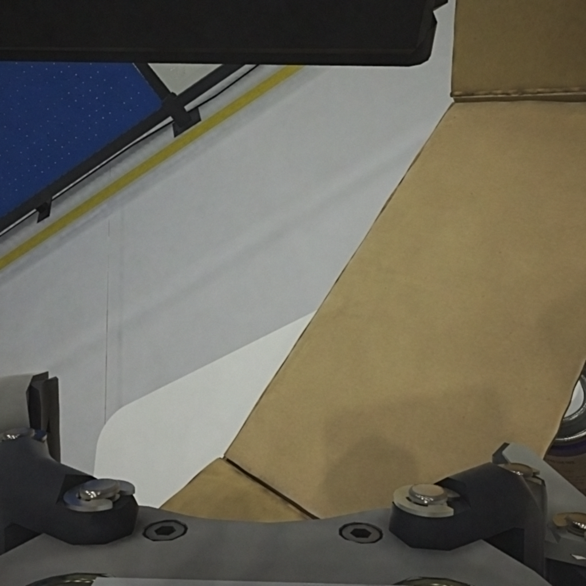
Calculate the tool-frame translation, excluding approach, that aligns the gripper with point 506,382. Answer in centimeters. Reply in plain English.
It's 8.5 cm right and 1.0 cm up in the gripper's frame.
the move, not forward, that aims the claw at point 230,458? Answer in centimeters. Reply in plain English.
Translate 2.3 cm left and 3.1 cm down.
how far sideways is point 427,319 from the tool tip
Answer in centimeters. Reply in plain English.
6.3 cm right, roughly.
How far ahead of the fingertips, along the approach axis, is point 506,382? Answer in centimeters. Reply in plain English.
I'd say 5.2 cm.
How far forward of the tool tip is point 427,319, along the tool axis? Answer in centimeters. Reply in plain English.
That'd be 8.5 cm.
